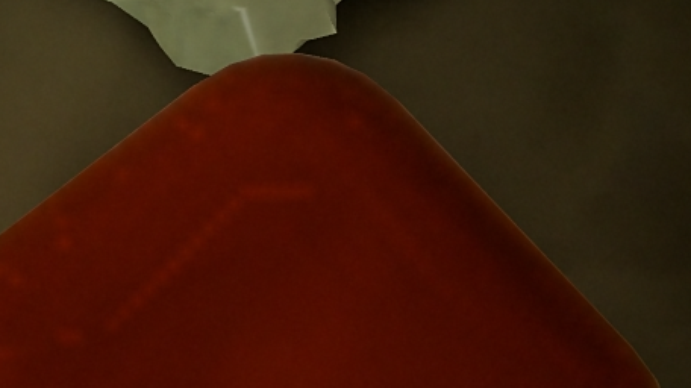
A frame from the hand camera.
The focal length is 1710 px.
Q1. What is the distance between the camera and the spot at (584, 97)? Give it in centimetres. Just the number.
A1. 17.8

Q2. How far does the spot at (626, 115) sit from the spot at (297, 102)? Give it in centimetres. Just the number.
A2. 8.2

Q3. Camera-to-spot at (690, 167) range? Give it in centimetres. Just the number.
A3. 17.6

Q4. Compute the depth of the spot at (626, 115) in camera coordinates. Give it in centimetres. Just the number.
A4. 17.8

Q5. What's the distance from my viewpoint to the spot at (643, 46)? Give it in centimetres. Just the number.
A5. 18.1

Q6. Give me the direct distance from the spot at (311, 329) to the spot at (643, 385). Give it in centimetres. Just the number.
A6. 2.0

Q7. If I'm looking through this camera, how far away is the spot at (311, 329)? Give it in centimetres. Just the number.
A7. 9.7

